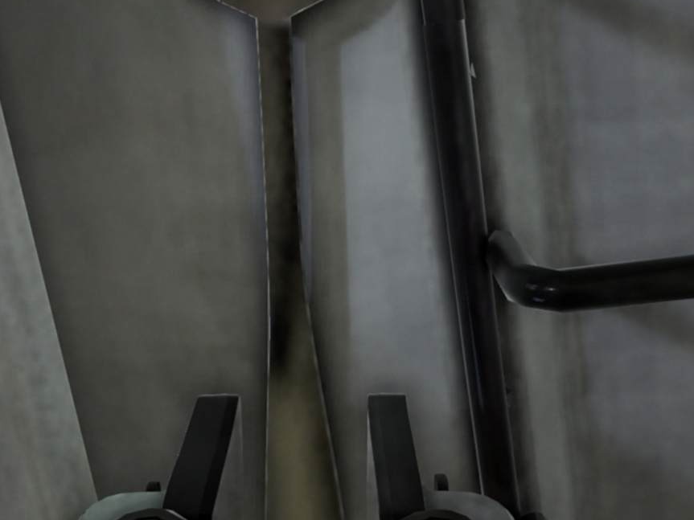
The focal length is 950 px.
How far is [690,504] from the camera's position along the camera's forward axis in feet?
0.68

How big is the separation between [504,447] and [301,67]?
0.08 m

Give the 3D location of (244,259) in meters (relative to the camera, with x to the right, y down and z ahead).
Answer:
(-0.019, 0.000, 0.176)

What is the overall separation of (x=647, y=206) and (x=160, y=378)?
0.10 meters

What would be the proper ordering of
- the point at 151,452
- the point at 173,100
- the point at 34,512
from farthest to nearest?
the point at 151,452, the point at 173,100, the point at 34,512

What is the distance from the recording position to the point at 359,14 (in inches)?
6.34

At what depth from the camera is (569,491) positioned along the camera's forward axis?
0.20 metres

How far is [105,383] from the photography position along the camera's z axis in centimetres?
18.7

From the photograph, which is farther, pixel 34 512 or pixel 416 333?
pixel 416 333

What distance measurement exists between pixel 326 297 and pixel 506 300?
0.04m

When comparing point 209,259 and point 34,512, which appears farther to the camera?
point 209,259

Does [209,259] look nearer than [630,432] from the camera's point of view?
Yes

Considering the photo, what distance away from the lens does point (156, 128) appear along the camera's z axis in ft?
0.56

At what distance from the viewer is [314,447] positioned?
180 mm

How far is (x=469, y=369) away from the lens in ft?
0.58

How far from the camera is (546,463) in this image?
197mm

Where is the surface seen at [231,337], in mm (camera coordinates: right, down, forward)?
(-22, 15, 181)

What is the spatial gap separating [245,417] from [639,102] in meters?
0.10

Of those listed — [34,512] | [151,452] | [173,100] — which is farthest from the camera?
[151,452]

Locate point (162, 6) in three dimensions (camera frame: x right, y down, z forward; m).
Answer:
(-0.032, -0.044, 0.164)

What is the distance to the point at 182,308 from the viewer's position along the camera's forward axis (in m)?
0.18

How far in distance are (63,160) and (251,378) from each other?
5.4 centimetres

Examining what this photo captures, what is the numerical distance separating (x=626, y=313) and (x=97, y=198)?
0.11 m
